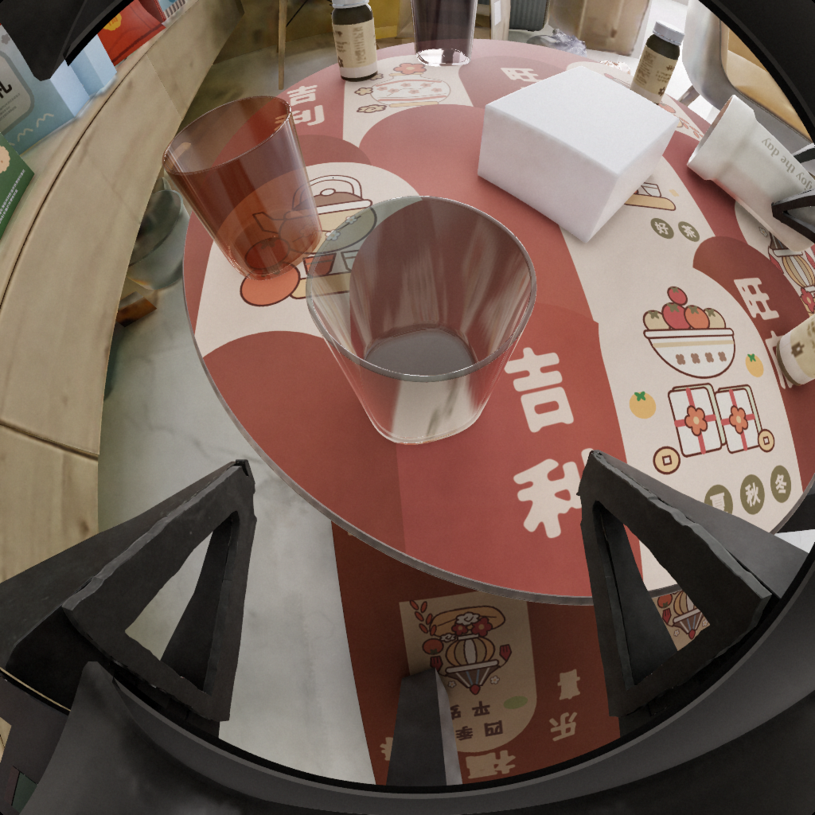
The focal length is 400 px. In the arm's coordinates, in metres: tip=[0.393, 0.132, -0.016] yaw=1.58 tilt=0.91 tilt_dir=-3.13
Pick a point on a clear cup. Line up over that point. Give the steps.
Clear cup: at (407, 274)
Going straight down, the gripper lands at: (417, 501)
Error right in the picture ≈ -0.002 m
Error up in the picture ≈ 0.088 m
Picture right, in the arm's axes = (cos(yaw), sin(yaw)) = (cos(1.58), sin(1.58)) = (-0.009, 1.000)
Picture up, in the arm's axes = (-sin(yaw), cos(yaw)) = (-1.000, -0.009)
Move = error right × picture right + error up × picture up = -0.002 × (-0.009, 1.000) + 0.088 × (-1.000, -0.009) = (-0.088, -0.003) m
Goal = tip + move = (0.393, 0.132) + (-0.088, -0.003) = (0.305, 0.129) m
Length of the move = √((-0.088)² + (-0.003)²) = 0.088 m
Already lined up (within 0.02 m)? 0.088 ≥ 0.02, so no
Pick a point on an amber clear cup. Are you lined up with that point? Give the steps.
Amber clear cup: at (224, 186)
Going straight down, the gripper lands at: (417, 501)
Error right in the picture ≈ -0.083 m
Error up in the picture ≈ 0.127 m
Picture right, in the arm's axes = (cos(yaw), sin(yaw)) = (cos(1.58), sin(1.58)) = (-0.009, 1.000)
Picture up, in the arm's axes = (-sin(yaw), cos(yaw)) = (-1.000, -0.009)
Move = error right × picture right + error up × picture up = -0.083 × (-0.009, 1.000) + 0.127 × (-1.000, -0.009) = (-0.126, -0.084) m
Goal = tip + move = (0.393, 0.132) + (-0.126, -0.084) = (0.267, 0.048) m
Length of the move = √((-0.126)² + (-0.084)²) = 0.151 m
Lined up (within 0.02 m)? 0.151 ≥ 0.02, so no
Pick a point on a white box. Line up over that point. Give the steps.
White box: at (587, 139)
Going straight down, the gripper lands at: (417, 501)
Error right in the picture ≈ 0.104 m
Error up in the picture ≈ 0.185 m
Picture right, in the arm's axes = (cos(yaw), sin(yaw)) = (cos(1.58), sin(1.58)) = (-0.009, 1.000)
Picture up, in the arm's axes = (-sin(yaw), cos(yaw)) = (-1.000, -0.009)
Move = error right × picture right + error up × picture up = 0.104 × (-0.009, 1.000) + 0.185 × (-1.000, -0.009) = (-0.186, 0.102) m
Goal = tip + move = (0.393, 0.132) + (-0.186, 0.102) = (0.207, 0.234) m
Length of the move = √((-0.186)² + 0.102²) = 0.212 m
Already lined up (within 0.02 m)? 0.212 ≥ 0.02, so no
